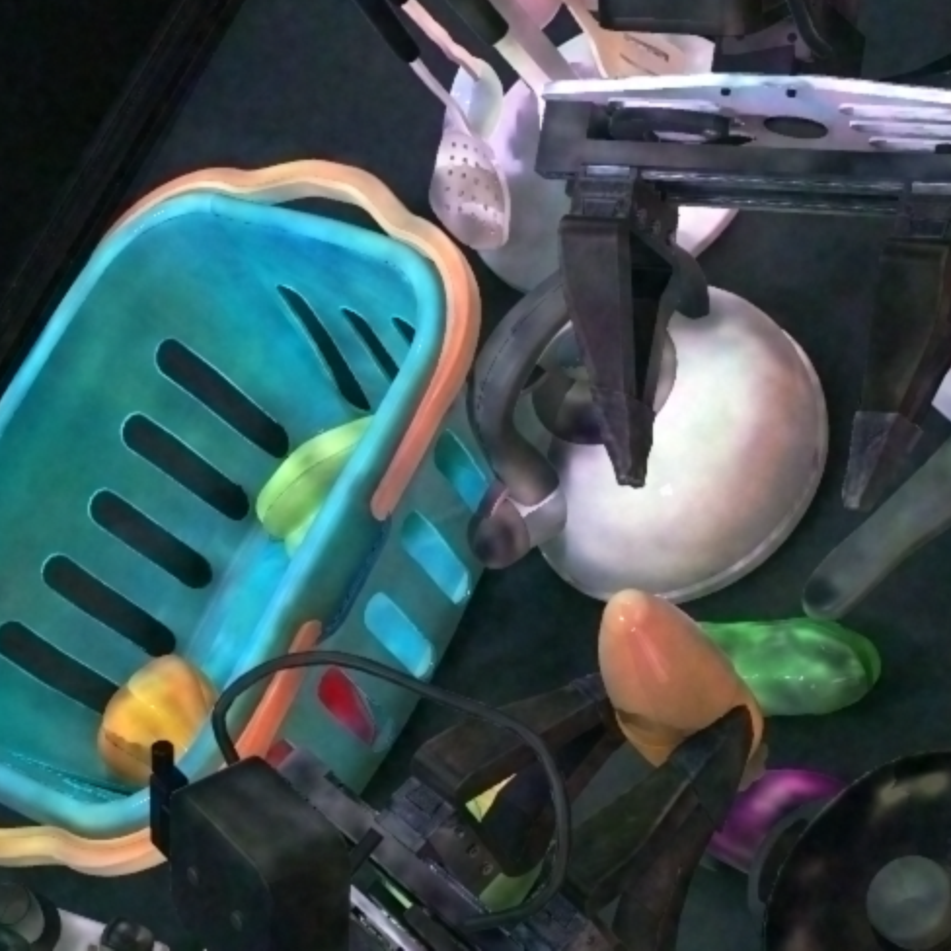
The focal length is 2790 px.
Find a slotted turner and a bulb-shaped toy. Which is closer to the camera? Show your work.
Slotted turner: pixel (614, 55), depth ≈ 108.9 cm
Bulb-shaped toy: pixel (659, 714), depth ≈ 77.9 cm
Depths: 77.9 < 108.9
Closer to the camera: bulb-shaped toy
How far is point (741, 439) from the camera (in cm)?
99.6
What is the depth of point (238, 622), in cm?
113.4
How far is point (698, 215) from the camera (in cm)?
110.8
